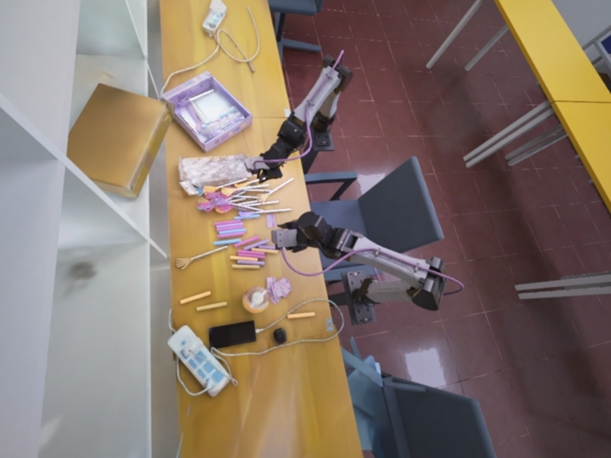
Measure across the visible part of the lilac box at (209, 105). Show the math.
Actual size ≈ 27.9 cm
Opposite edges: (184, 129), (227, 89)
Size in the image = √((227 − 184)² + (129 − 89)²) = 59 px
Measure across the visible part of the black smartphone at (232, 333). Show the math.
Actual size ≈ 16.5 cm
Opposite edges: (209, 338), (255, 330)
Size in the image = √((255 − 209)² + (338 − 330)²) = 47 px
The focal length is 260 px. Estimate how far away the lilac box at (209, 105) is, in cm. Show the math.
Distance from the camera = focal length × actual size ÷ size in the image = 260 × 27.9 ÷ 59 = 122.9 cm
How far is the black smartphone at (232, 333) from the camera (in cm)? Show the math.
Distance from the camera = focal length × actual size ÷ size in the image = 260 × 16.5 ÷ 47 = 91.3 cm
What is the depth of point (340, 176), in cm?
136.3
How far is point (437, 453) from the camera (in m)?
1.066
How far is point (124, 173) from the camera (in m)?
0.737
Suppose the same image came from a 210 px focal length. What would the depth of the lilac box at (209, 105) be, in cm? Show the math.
Distance from the camera = focal length × actual size ÷ size in the image = 210 × 27.9 ÷ 59 = 99.3 cm
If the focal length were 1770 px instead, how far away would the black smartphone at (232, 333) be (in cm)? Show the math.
Distance from the camera = focal length × actual size ÷ size in the image = 1770 × 16.5 ÷ 47 = 621.4 cm
